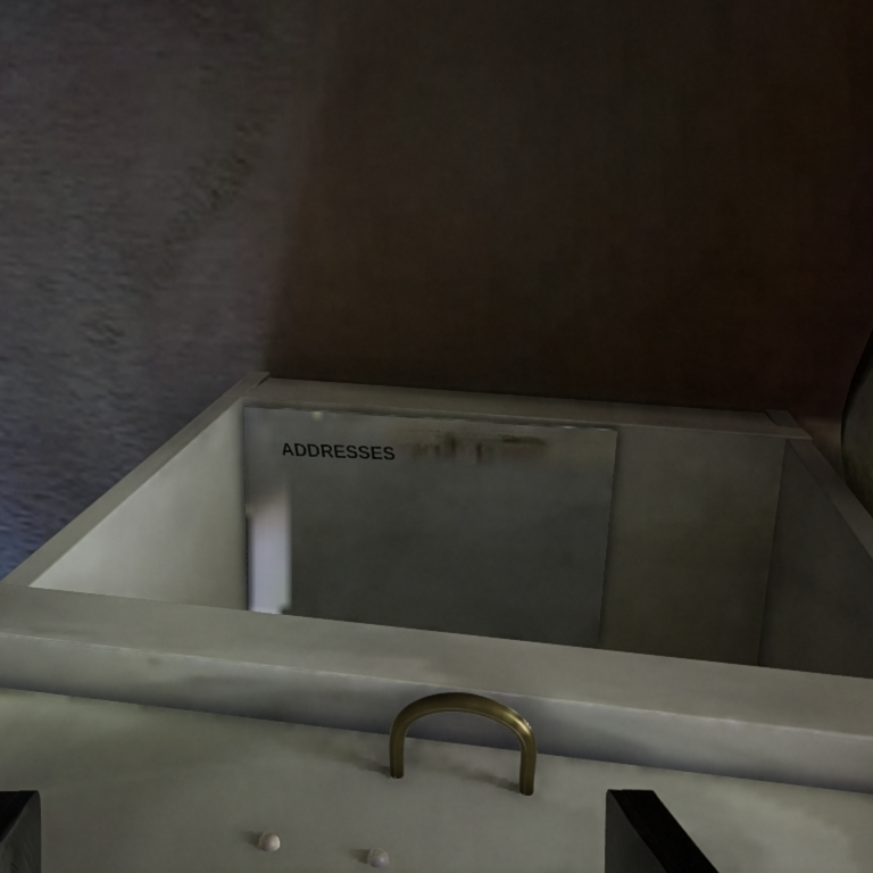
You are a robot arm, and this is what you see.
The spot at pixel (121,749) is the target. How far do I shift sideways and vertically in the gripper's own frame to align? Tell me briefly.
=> It's 7.9 cm to the left and 7.0 cm down.
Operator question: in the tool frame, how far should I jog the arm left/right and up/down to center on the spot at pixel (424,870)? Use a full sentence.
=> It's 3.0 cm to the right and 8.7 cm down in the gripper's frame.
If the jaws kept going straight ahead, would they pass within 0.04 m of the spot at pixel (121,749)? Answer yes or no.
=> no
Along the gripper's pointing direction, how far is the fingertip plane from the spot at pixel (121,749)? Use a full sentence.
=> To be level with the spot at pixel (121,749), the gripper must still advance 22.4 cm.
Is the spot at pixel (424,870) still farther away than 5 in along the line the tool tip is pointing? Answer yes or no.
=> yes
